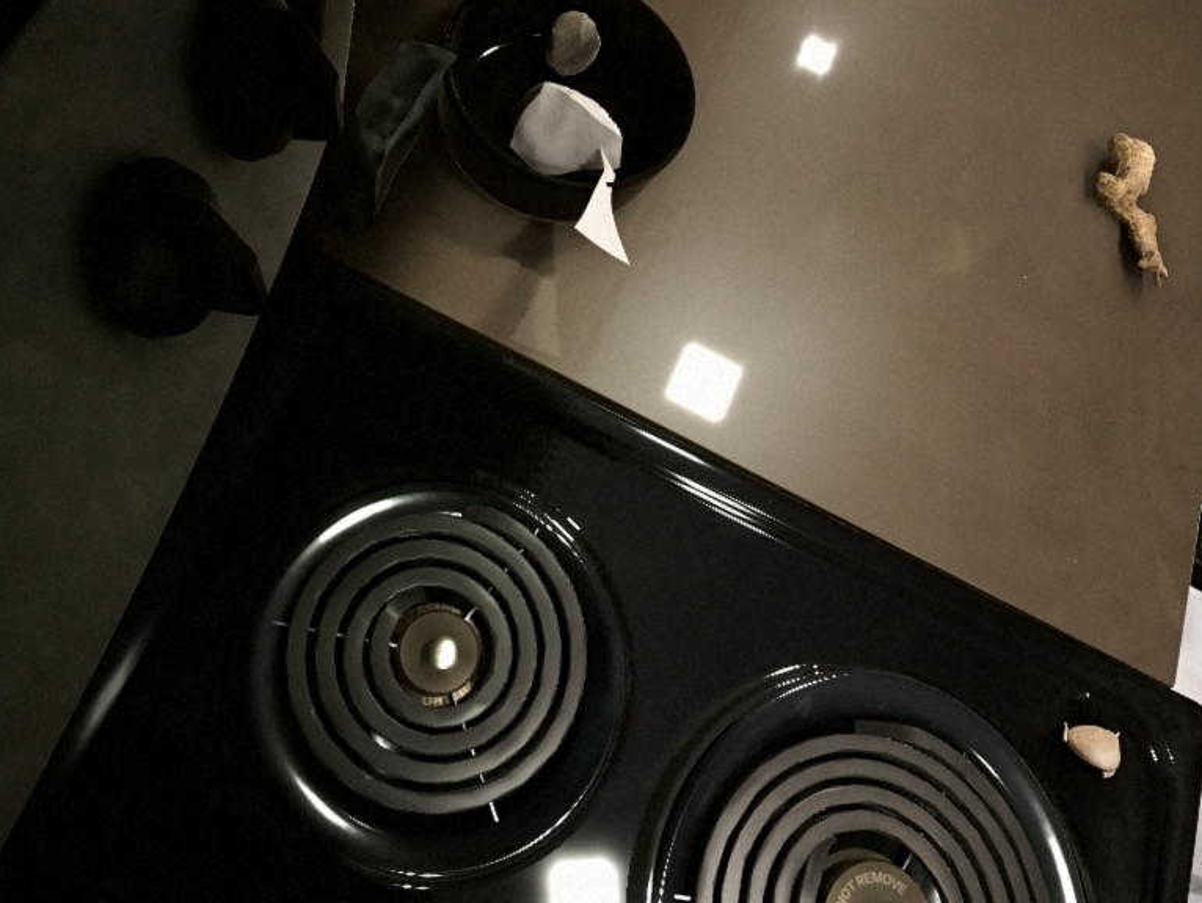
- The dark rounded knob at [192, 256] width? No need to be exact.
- roughly 0.04 meters
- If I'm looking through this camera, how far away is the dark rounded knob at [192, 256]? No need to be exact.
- roughly 0.27 meters
